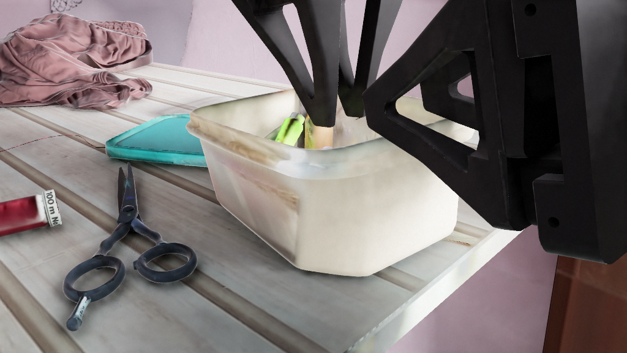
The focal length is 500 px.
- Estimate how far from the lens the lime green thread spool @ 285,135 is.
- 27.7 centimeters
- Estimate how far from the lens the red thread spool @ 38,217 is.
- 25.8 centimeters
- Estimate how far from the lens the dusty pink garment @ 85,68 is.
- 60.1 centimeters
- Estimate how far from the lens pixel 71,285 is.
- 20.7 centimeters
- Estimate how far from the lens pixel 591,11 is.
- 9.7 centimeters
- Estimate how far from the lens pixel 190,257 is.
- 22.2 centimeters
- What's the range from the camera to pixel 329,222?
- 19.9 centimeters
